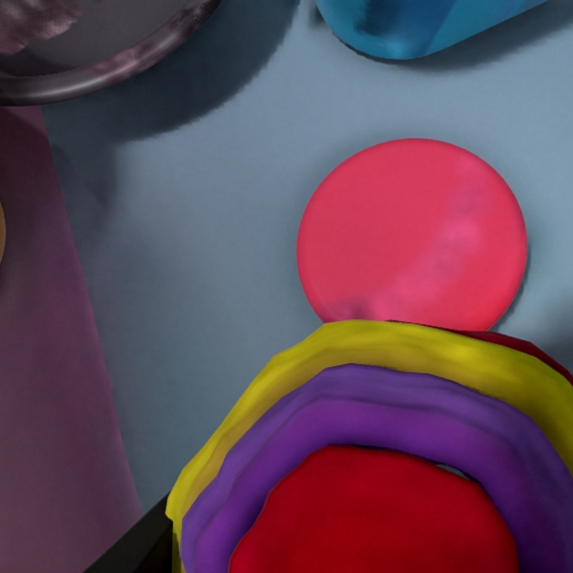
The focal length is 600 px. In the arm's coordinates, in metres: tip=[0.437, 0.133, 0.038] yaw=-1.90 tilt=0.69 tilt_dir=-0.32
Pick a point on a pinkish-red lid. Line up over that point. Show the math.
Pinkish-red lid: at (433, 237)
Where the gripper would land: (400, 447)
Gap right in the image ≈ 0.013 m
Gap up in the image ≈ 0.063 m
Image right, in the arm's axes = (cos(yaw), sin(yaw)) = (cos(-1.90), sin(-1.90)) = (-0.323, -0.946)
Image up, in the arm's axes = (-sin(yaw), cos(yaw)) = (0.946, -0.323)
Move = gap right × image right + gap up × image up = 0.013 × (-0.323, -0.946) + 0.063 × (0.946, -0.323) = (0.055, -0.033) m
New position = tip + move = (0.437, 0.133) + (0.055, -0.033) = (0.492, 0.100) m
Length of the move = √(0.055² + (-0.033)²) = 0.064 m
Already lined up (within 0.02 m)? 0.064 ≥ 0.02, so no
